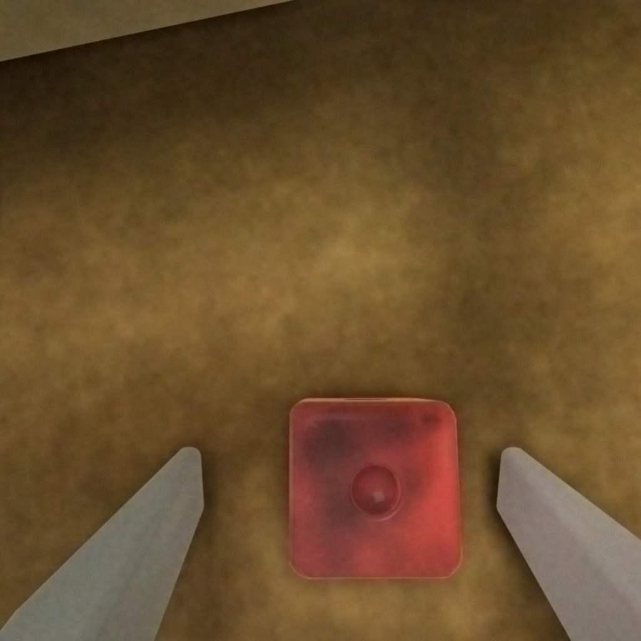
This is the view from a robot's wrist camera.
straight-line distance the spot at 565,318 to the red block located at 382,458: 7.2 cm
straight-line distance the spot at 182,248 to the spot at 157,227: 1.0 cm
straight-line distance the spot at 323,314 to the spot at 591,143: 9.2 cm
